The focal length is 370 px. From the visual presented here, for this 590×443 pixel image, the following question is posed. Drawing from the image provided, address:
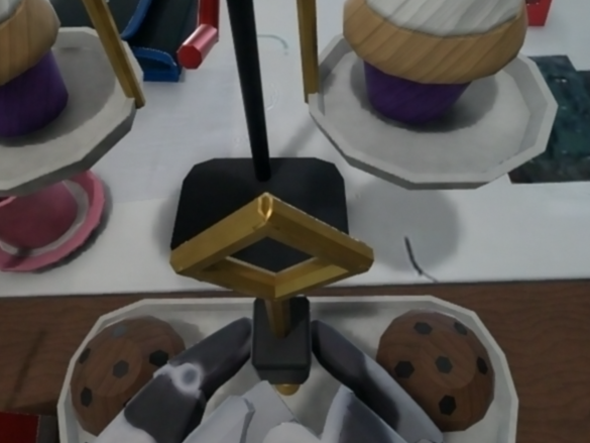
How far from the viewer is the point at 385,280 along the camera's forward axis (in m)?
0.257

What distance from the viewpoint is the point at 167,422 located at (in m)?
0.097

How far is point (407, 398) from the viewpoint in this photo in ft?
0.343

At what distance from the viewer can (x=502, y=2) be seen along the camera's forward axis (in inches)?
3.27

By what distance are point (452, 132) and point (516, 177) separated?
224mm

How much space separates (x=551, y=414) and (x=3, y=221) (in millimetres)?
339

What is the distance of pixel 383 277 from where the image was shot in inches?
10.18

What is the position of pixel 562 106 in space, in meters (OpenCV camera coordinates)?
(0.242, -0.105, 0.337)

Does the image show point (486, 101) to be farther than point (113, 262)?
No

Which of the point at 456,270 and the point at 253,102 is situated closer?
the point at 253,102

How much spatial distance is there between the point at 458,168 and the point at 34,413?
25.8 cm

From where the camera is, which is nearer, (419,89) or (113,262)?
(419,89)

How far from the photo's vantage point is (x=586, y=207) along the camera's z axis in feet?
0.933

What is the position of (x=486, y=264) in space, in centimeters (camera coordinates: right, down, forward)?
(13.2, 2.9, 26.2)

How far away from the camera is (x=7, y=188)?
0.103m

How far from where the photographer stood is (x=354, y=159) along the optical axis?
0.348ft

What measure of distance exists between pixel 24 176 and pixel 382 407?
117 millimetres
